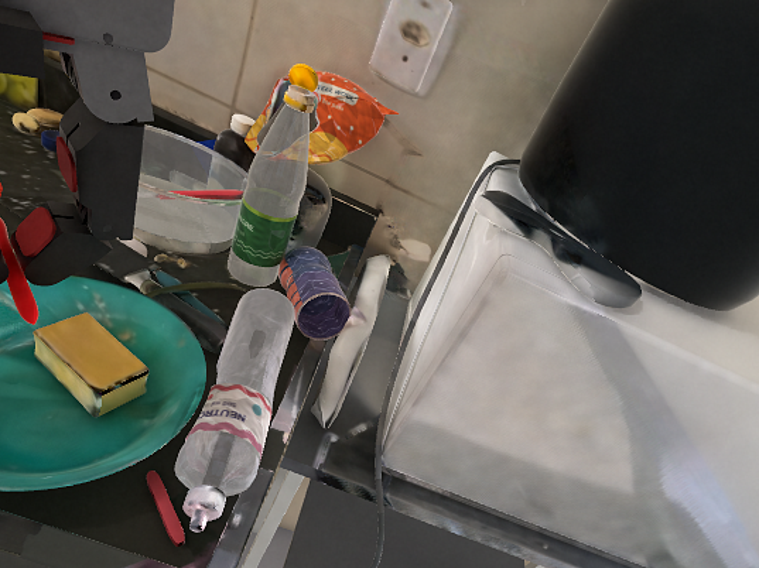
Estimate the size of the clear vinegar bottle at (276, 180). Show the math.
Physical span ~ 21.3 cm
Opposite edges: (250, 285), (294, 110)
Span in the image = sqrt((294 - 250)**2 + (285 - 110)**2) = 180 px
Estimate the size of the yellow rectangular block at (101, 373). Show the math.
Physical span ~ 9.0 cm
Opposite edges: (54, 323), (128, 401)
Span in the image = sqrt((128 - 54)**2 + (401 - 323)**2) = 108 px
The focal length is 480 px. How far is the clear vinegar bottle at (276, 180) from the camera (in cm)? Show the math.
Distance from the camera = focal length * physical span / span in the image = 480 * 21.3 / 180 = 56.8 cm
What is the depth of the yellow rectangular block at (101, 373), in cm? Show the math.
Distance from the camera = focal length * physical span / span in the image = 480 * 9.0 / 108 = 40.0 cm
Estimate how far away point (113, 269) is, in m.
0.519
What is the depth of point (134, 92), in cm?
29.1
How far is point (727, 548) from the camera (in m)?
0.542
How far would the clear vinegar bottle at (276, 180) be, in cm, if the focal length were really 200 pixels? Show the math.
Distance from the camera = focal length * physical span / span in the image = 200 * 21.3 / 180 = 23.7 cm
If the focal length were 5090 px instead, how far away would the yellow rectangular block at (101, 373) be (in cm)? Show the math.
Distance from the camera = focal length * physical span / span in the image = 5090 * 9.0 / 108 = 424.2 cm
